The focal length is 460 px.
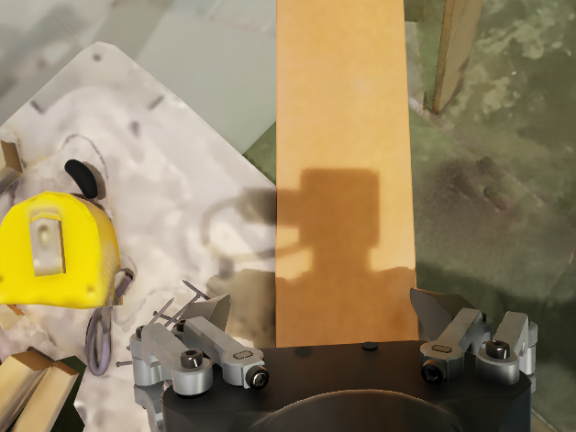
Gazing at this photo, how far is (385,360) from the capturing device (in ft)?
0.420

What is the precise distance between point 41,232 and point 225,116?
0.536 m

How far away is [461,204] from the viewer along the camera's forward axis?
0.956 meters

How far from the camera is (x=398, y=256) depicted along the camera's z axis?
0.896 feet

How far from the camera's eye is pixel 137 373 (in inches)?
6.01

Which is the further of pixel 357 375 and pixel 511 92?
pixel 511 92

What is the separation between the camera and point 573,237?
941 mm

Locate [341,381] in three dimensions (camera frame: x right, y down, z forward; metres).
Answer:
(0.014, 0.042, 0.118)

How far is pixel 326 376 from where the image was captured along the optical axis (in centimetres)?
12.1

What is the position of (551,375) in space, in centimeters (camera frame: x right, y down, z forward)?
(51.8, 31.3, 90.1)

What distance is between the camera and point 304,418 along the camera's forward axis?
0.276ft

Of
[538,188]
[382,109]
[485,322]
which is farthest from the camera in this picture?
[538,188]

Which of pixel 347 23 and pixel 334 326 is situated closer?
pixel 334 326

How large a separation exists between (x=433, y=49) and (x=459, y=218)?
37.8cm

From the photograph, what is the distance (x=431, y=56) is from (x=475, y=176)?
0.283 metres

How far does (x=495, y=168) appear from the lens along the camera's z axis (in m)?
0.966

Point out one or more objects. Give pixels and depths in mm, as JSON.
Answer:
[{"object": "yellow tape measure", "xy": [42, 258], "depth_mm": 264}, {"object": "offcut", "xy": [12, 316], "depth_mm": 286}]

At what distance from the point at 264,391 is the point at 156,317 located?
187 millimetres
